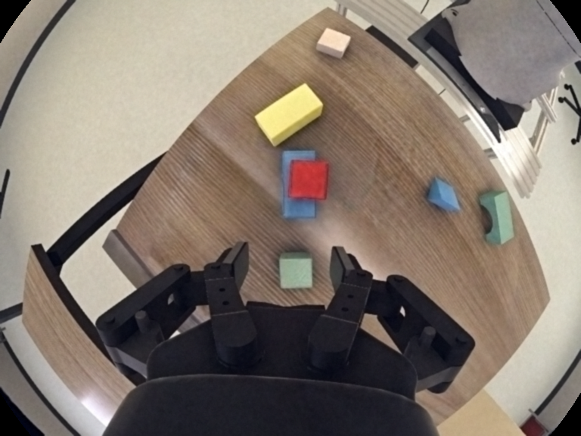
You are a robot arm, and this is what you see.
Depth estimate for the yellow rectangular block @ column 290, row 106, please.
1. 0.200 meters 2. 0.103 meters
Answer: 1
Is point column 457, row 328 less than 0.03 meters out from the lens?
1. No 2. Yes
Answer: 1
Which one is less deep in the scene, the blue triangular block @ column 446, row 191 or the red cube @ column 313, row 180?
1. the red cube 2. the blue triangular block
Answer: 1
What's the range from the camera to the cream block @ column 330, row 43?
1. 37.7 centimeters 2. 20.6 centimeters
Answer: 2
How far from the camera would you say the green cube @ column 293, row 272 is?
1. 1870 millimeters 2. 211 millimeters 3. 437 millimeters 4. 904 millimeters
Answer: 2
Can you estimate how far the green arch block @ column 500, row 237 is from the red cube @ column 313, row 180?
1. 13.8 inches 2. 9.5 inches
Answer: 2
